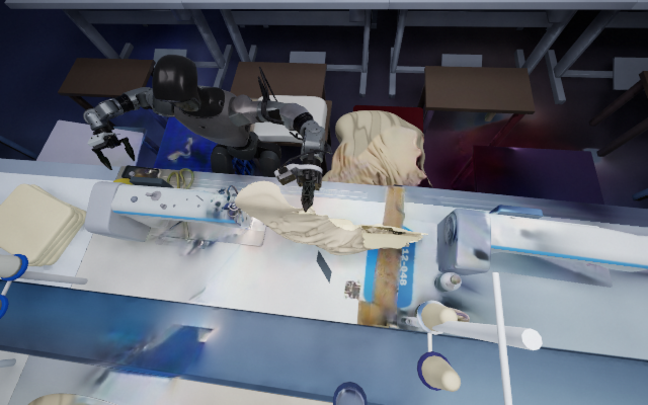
distance from camera to the white machine at (190, 210)? Roughly 93.5cm
closer one? the thread stand at (436, 321) / the point at (275, 318) The thread stand at (436, 321)
How long would a straight line from the cream cloth garment at (294, 228) to the small bottle at (444, 280) be? Roughly 49.8cm
closer one? the point at (383, 306) / the point at (132, 136) The point at (383, 306)
